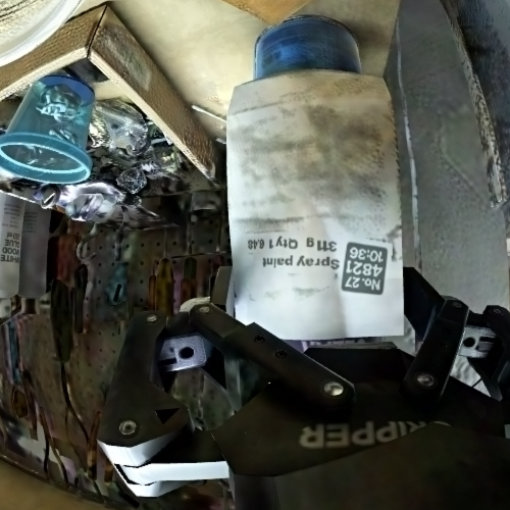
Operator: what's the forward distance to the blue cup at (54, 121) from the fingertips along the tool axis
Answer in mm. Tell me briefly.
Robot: Roughly 29 mm ahead of the tips.
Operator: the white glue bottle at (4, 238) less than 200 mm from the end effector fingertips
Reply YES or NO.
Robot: NO
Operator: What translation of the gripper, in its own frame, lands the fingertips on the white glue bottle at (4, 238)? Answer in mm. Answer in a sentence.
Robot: The fingertips will meet the white glue bottle at (4, 238) after a gripper-frame move of 358 mm left, 20 mm down and 157 mm forward.
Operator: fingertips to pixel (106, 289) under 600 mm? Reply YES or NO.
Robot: YES
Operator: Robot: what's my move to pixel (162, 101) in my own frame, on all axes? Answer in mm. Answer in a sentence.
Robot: I'd say 95 mm left, 97 mm up and 69 mm forward.
